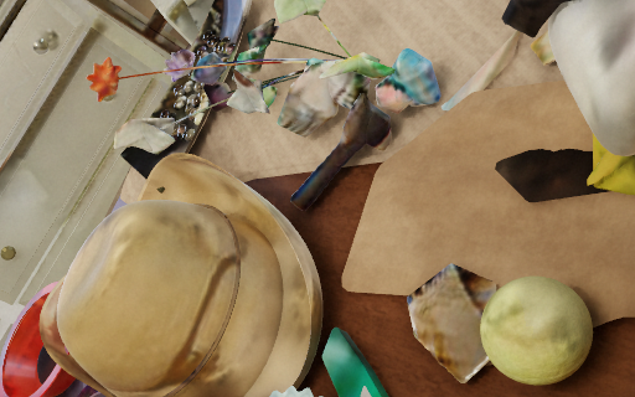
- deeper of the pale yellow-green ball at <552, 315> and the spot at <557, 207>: spot at <557, 207>
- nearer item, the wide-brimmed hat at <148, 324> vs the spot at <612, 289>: spot at <612, 289>
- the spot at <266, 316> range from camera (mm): 689
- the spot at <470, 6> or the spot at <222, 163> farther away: spot at <222, 163>
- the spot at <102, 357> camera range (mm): 654
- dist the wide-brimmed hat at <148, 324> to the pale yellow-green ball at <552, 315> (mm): 315
